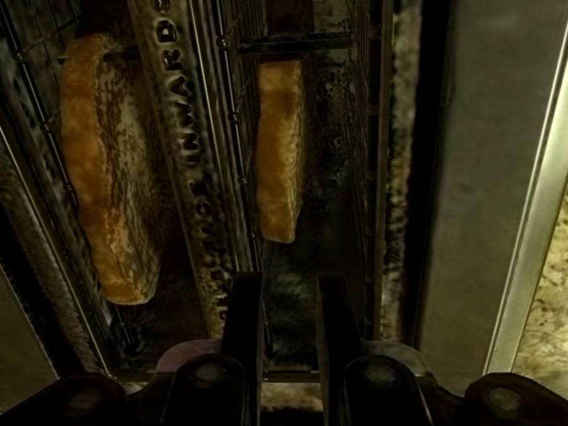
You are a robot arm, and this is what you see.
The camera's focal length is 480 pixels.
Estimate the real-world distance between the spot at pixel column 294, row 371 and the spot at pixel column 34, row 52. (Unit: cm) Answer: 13.7 cm
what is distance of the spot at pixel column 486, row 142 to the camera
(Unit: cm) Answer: 10.2 cm
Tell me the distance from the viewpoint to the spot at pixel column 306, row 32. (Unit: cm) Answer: 19.6 cm
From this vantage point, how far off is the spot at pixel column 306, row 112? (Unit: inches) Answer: 6.6 in
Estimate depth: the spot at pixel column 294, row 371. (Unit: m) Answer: 0.178 m
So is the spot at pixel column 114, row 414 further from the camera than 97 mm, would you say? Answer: Nope
